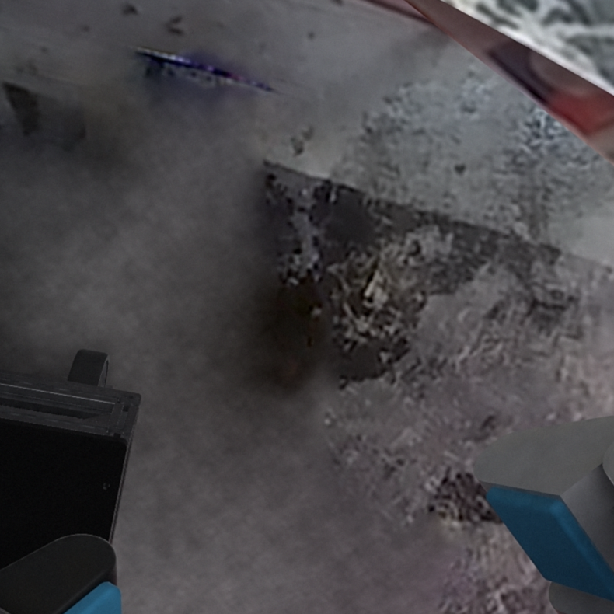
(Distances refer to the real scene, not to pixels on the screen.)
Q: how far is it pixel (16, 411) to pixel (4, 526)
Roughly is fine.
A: Around 14 cm.
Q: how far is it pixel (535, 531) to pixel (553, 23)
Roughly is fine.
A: Around 16 cm.
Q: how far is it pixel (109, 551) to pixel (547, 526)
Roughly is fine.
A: Around 8 cm.
